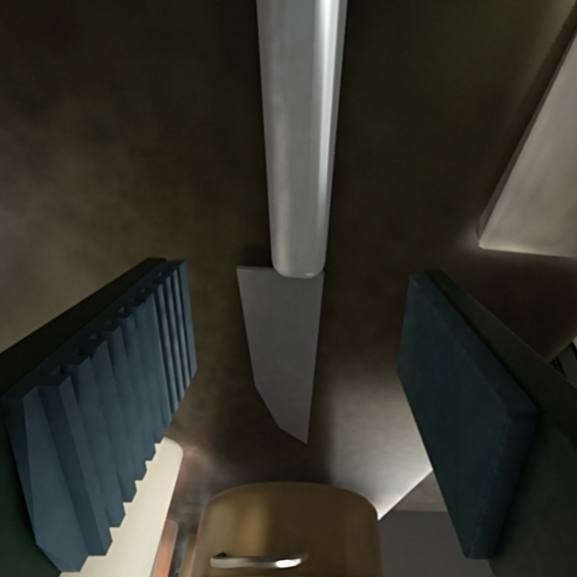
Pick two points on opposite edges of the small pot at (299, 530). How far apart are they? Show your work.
Actual size ≈ 17.6 cm
Opposite edges: (195, 542), (380, 542)
Size in the image = 380 − 195 = 185 px
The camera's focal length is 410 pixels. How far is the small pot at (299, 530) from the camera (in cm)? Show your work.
Depth = focal length × actual size ÷ size in the image = 410 × 17.6 ÷ 185 = 39.0 cm
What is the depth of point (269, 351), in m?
0.208
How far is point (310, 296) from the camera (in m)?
0.173
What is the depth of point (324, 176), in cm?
12.1
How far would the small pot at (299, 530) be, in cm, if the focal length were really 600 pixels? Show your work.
Depth = focal length × actual size ÷ size in the image = 600 × 17.6 ÷ 185 = 57.1 cm
